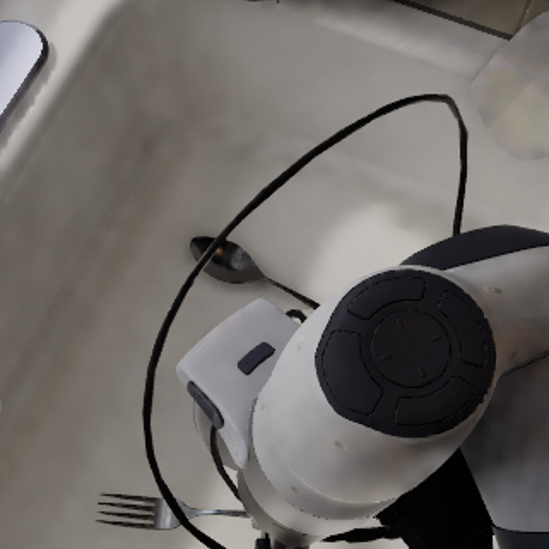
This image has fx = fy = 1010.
The depth of the silver fork at pixel (166, 522) is 72.3 centimeters.
From the camera, the paper towel at pixel (536, 108) is more distant than the spot at pixel (298, 481) by 24.5 centimeters.
The Euclidean distance from the silver fork at pixel (166, 522) to the paper towel at pixel (536, 108) measures 39.6 centimeters.
Behind the spot at pixel (460, 286), at a greater camera distance, sits the silver utensil at pixel (233, 272), by 46.4 centimeters.
Measured from the camera, the spot at pixel (546, 476) is 43.5 centimeters away.
Between the spot at pixel (252, 318) and the spot at pixel (537, 153), the nearer to the camera turns out to be the spot at pixel (252, 318).
Of the spot at pixel (525, 329) and the spot at pixel (459, 455), the one with the larger depth is the spot at pixel (459, 455).
